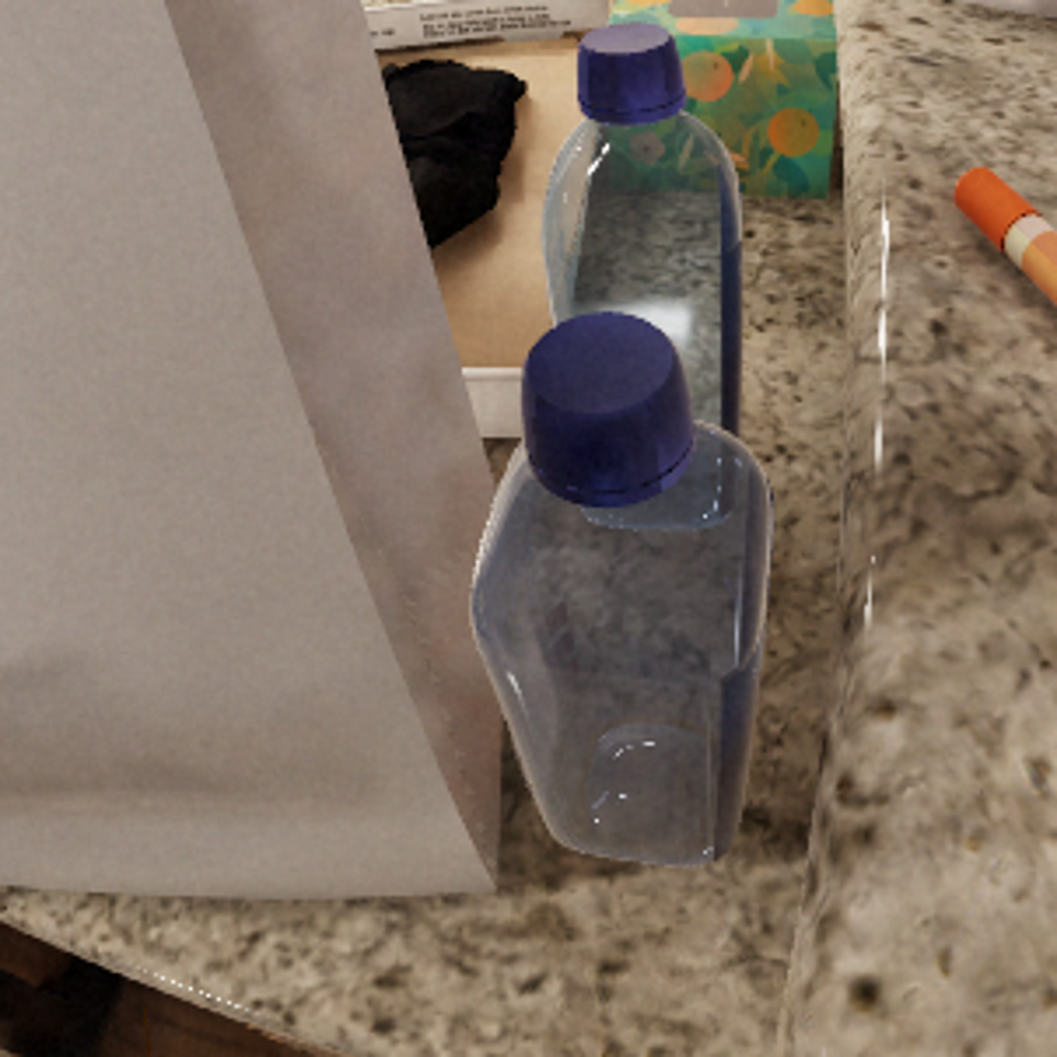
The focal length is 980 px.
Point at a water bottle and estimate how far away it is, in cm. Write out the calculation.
Location: (663, 705)
Opposite edges: (472, 621), (762, 652)
Span in the image = √((762 − 472)² + (652 − 621)²) = 292 px
Real span ≈ 5.8 cm
Distance from the camera = focal length × real span / span in the image = 980 × 5.8 / 292 = 19.5 cm
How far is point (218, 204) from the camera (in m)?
0.116
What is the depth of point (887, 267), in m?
0.264
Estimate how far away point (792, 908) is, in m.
0.262
